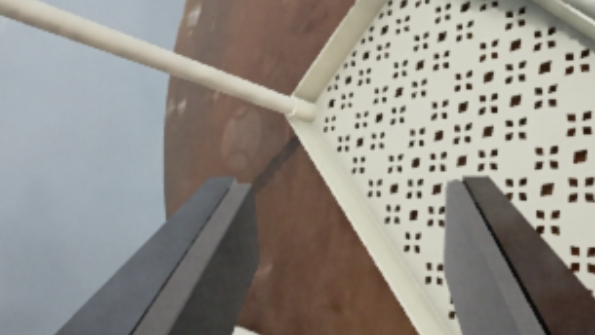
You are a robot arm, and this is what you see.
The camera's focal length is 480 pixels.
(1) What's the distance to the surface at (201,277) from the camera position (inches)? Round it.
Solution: 2
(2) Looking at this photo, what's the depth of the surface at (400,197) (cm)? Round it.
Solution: 34
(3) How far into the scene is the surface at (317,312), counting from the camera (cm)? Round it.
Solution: 40
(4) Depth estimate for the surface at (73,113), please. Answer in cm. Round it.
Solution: 149
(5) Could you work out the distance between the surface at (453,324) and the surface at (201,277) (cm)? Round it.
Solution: 28
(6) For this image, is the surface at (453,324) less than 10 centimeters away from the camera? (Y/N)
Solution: N
